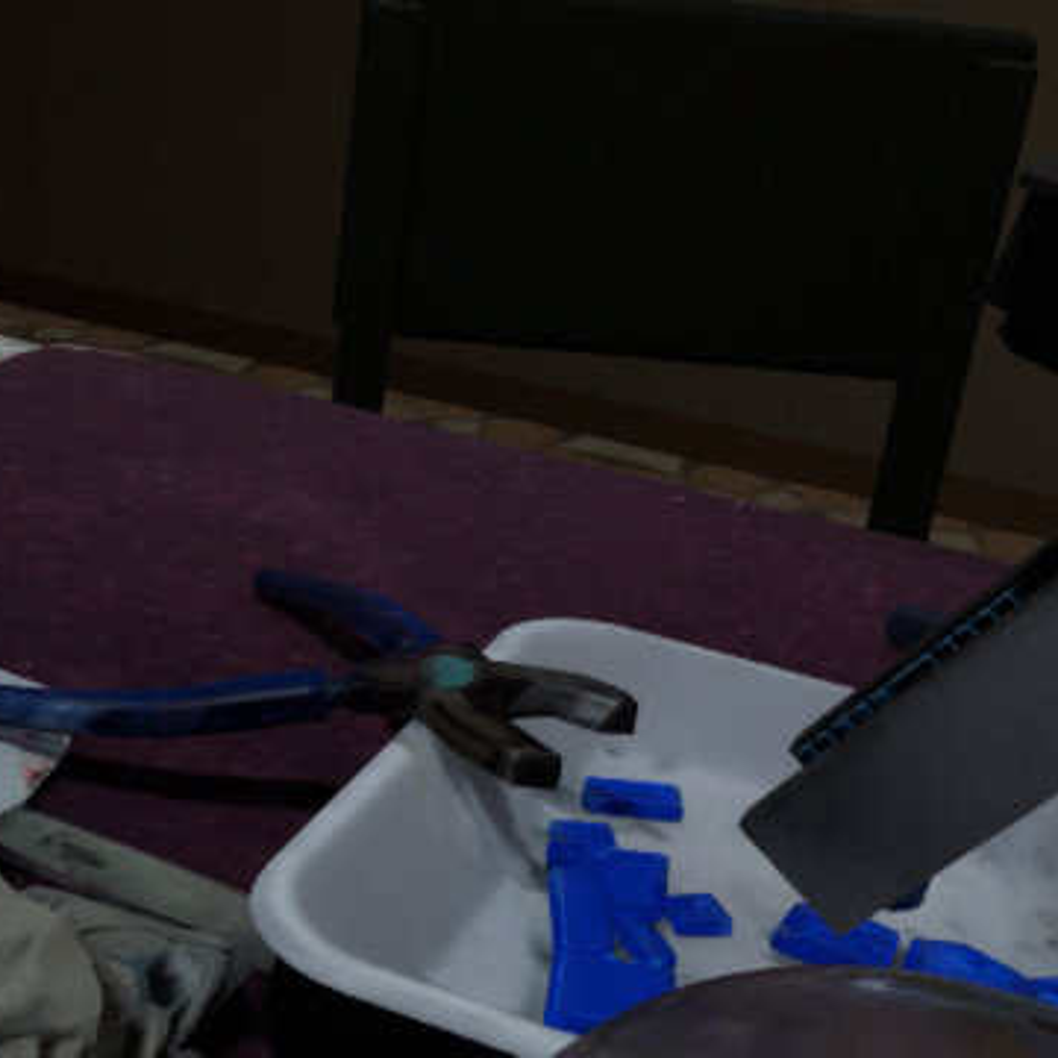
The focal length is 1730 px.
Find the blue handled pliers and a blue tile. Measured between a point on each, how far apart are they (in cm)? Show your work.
Blue handled pliers: pixel (492, 692), depth ≈ 34.1 cm
Blue tile: pixel (633, 803), depth ≈ 35.1 cm
Difference in the image plane ≈ 3.8 cm
Depth difference = 35.1 - 34.1 = 1.0 cm
Total distance = √(difference in the image plane² + depth difference²) = √(3.8² + 1.0²) = 3.9 cm
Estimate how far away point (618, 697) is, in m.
0.339
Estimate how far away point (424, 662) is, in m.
0.347
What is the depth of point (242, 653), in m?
0.415
